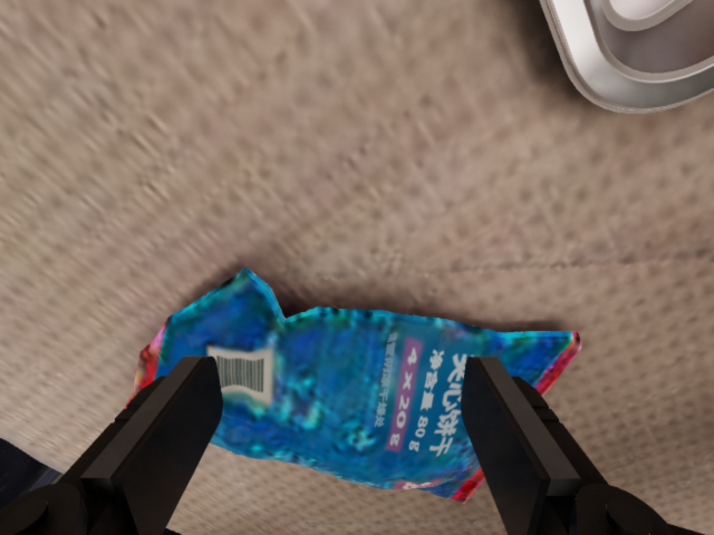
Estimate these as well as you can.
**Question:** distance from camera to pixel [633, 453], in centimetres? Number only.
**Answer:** 18.3

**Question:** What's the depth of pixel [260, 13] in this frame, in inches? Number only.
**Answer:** 3.6

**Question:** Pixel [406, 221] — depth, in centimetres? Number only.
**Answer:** 12.1

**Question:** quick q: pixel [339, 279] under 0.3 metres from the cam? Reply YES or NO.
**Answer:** YES

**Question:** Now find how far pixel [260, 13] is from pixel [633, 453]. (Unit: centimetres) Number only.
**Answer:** 26.9

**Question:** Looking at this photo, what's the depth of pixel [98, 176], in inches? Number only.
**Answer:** 4.5

